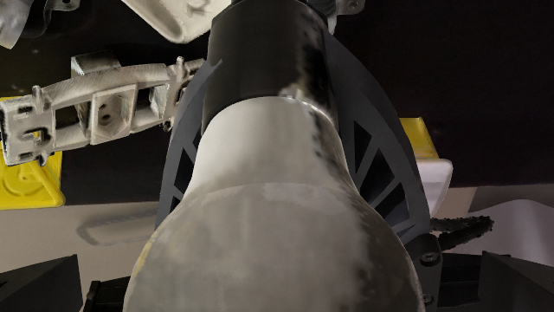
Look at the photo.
| TCP correction for the point at (347, 61) | Right: 2 cm and up: 4 cm. |
| the point at (378, 42) relative offset (hand frame) | Right: 6 cm, up: 2 cm and forward: 23 cm. |
| the point at (3, 208) from gripper fingertips | 32 cm. |
